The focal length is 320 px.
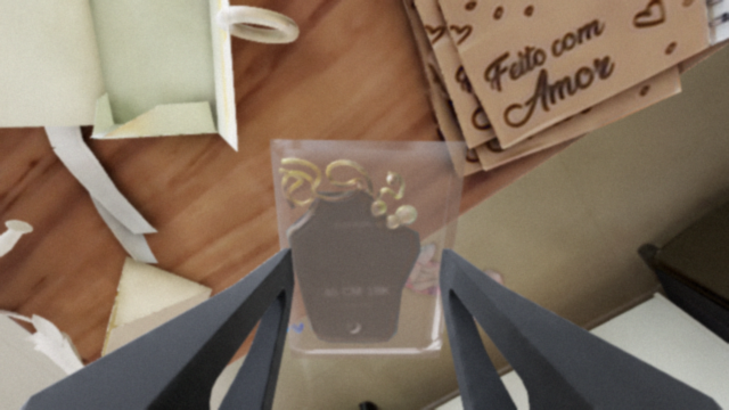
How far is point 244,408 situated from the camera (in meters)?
0.088

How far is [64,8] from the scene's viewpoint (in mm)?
192

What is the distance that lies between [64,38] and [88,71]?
0.066ft

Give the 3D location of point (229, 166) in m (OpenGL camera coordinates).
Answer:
(-0.103, 0.029, -0.241)

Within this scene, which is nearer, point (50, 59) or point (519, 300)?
point (519, 300)

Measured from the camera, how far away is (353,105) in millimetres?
226

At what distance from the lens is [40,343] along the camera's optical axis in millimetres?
264

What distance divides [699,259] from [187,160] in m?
1.529

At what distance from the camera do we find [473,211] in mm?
1201

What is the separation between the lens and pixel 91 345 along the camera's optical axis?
300mm

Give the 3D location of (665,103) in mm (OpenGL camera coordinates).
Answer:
(1014, 343, -1066)

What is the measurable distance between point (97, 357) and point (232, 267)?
0.176 m

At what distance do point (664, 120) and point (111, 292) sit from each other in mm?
1533

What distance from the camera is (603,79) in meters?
0.201

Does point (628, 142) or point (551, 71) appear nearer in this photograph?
point (551, 71)

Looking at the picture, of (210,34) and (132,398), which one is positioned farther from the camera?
(210,34)

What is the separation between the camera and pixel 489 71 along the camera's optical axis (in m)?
0.201
